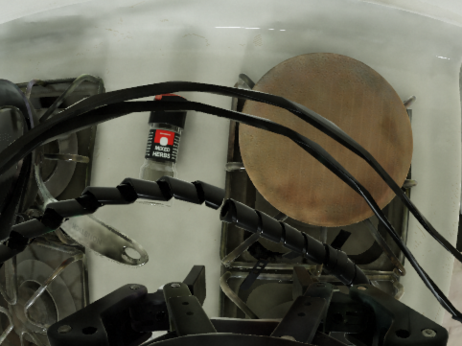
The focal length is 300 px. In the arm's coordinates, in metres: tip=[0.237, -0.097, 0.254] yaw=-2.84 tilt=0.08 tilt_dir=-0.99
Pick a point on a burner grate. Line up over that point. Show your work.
Burner grate: pixel (388, 251)
Spot straight below the gripper: (255, 240)
Offset right in the picture ≈ 0.141 m
Offset up in the picture ≈ -0.006 m
Picture right, in the arm's axes = (cos(yaw), sin(yaw)) = (cos(-2.84), sin(-2.84)) = (-0.955, -0.297)
Picture up, in the arm's axes = (-sin(yaw), cos(yaw)) = (0.297, -0.955)
Move = offset right × picture right + offset up × picture up = 0.141 × (-0.955, -0.297) + (-0.006) × (0.297, -0.955) = (-0.136, -0.036) m
New position = tip + move = (0.237, -0.097) + (-0.136, -0.036) = (0.101, -0.133) m
Distance to move = √((-0.136)² + (-0.036)²) = 0.141 m
Already lined up (within 0.02 m)? 0.141 ≥ 0.02, so no
